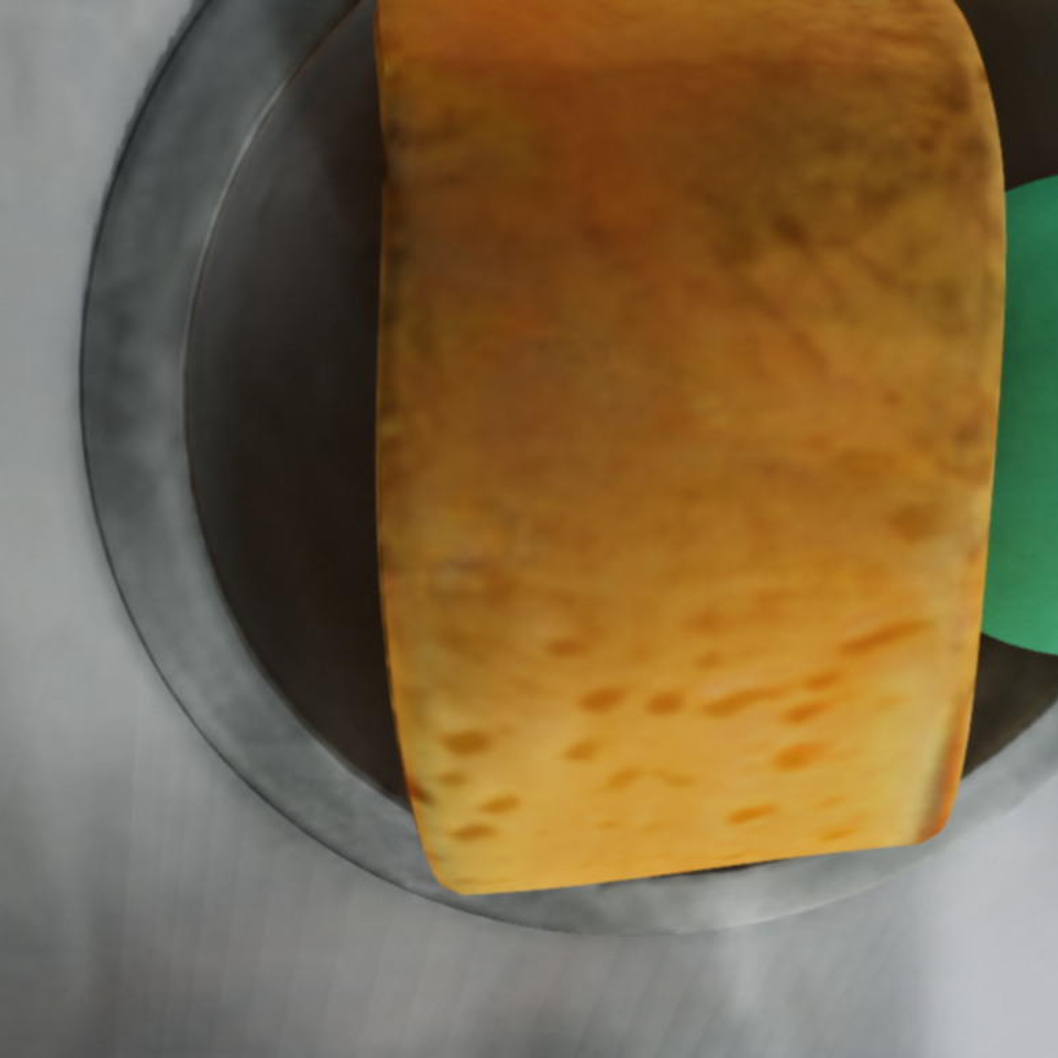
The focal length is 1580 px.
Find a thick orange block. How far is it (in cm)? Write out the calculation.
Position in the image: (688, 320)
Opposite edges: (376, 447), (995, 444)
Size in the image = sqrt((995 - 376)**2 + (447 - 444)**2) = 619 px
True size ~ 5.7 cm
Depth = focal length * true size / size in the image = 1580 * 5.7 / 619 = 14.5 cm
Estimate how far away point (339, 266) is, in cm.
22.8
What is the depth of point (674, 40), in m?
0.155
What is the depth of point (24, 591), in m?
0.194
